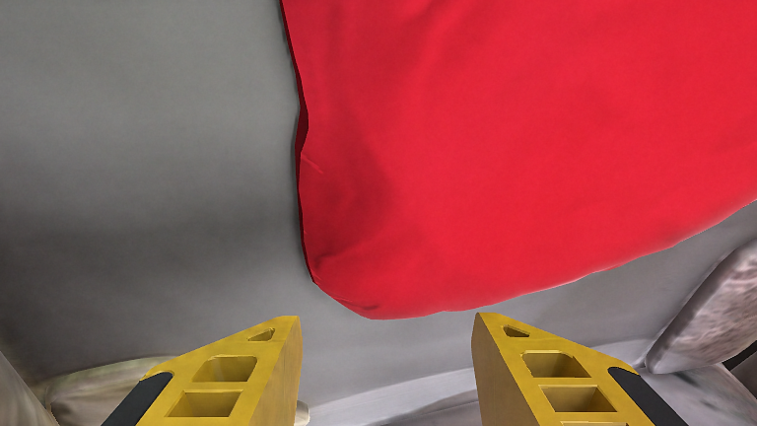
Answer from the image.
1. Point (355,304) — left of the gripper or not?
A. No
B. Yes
B
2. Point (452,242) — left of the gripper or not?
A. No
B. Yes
A
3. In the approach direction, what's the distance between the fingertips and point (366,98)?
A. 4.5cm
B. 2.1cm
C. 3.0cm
A
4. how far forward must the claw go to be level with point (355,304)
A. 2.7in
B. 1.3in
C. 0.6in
A
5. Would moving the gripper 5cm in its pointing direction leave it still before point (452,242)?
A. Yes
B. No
A
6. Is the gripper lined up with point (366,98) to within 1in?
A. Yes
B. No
B
